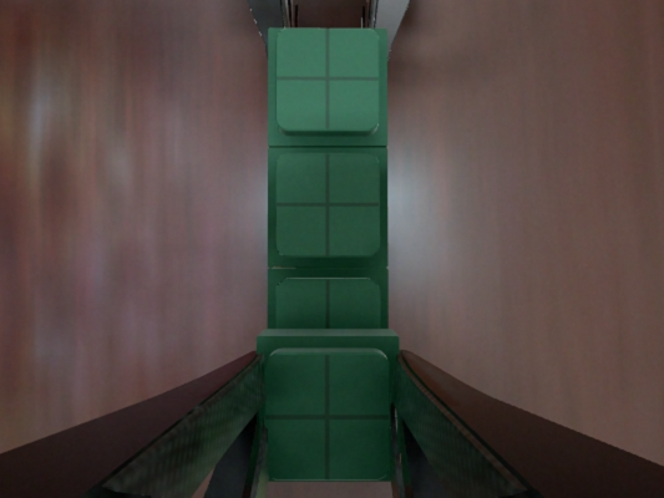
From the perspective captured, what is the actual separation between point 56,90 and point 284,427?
0.772 feet

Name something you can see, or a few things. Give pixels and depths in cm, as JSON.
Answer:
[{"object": "green toy block", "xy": [351, 371], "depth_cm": 8.2}]

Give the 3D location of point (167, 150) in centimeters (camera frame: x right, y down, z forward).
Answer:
(-9.0, -5.4, 22.0)

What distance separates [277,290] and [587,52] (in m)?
0.23

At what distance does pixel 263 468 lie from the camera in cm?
7.8

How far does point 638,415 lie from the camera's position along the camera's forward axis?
0.21m

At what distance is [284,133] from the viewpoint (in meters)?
0.10

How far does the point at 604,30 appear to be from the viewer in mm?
219

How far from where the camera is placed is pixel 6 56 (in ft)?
0.73

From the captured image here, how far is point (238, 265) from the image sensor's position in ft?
0.71

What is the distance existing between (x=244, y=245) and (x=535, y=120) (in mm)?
174

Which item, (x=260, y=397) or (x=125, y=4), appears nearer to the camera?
(x=260, y=397)

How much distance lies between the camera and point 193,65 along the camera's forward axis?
0.726 feet

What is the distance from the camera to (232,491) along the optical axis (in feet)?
0.24

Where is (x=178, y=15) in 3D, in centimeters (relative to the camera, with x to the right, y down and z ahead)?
(-8.5, -13.0, 22.2)

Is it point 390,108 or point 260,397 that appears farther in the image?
point 390,108

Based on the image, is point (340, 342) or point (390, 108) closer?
point (340, 342)

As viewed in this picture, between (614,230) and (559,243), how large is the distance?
0.101 ft
